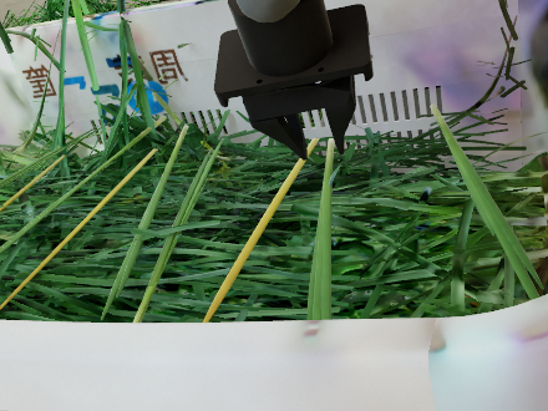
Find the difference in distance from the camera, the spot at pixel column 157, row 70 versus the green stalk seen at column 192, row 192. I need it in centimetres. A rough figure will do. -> 17 centimetres
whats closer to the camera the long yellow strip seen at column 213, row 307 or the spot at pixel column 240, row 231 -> the long yellow strip seen at column 213, row 307
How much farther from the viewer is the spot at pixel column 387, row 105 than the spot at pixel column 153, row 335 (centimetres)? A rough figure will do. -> 42 centimetres
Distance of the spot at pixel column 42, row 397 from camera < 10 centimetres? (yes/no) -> no
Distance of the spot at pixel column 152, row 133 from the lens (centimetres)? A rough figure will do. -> 69 centimetres
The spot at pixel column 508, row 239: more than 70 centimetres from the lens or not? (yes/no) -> no
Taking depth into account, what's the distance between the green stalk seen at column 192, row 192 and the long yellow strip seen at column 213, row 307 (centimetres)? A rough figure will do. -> 16 centimetres
